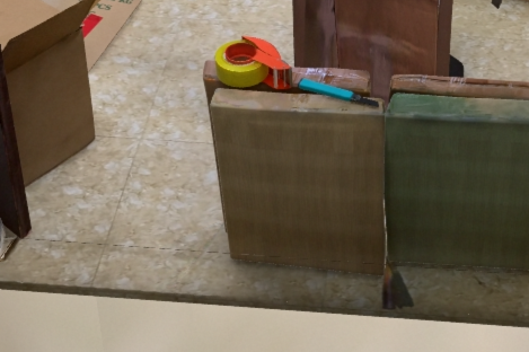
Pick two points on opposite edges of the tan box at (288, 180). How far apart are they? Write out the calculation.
Real size ~ 41.1 cm
Endpoints: (220, 176), (383, 187)
Apparent size = sqrt((383 - 220)**2 + (187 - 176)**2) = 163 px
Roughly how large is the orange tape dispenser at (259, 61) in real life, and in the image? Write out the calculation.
Real size ~ 17.7 cm
Endpoints: (215, 60), (287, 63)
Apparent size = sqrt((287 - 215)**2 + (63 - 60)**2) = 72 px
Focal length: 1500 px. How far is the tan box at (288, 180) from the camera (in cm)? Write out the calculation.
Depth = focal length * real size / apparent size = 1500 * 41.1 / 163 = 378.2 cm
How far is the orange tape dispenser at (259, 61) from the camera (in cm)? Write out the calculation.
Depth = focal length * real size / apparent size = 1500 * 17.7 / 72 = 368.8 cm
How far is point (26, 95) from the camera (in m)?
4.112
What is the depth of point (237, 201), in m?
3.825
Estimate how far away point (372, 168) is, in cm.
366.5
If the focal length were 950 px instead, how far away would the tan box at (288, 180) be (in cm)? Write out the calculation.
Depth = focal length * real size / apparent size = 950 * 41.1 / 163 = 239.5 cm
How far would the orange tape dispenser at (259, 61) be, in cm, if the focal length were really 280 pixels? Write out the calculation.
Depth = focal length * real size / apparent size = 280 * 17.7 / 72 = 68.8 cm
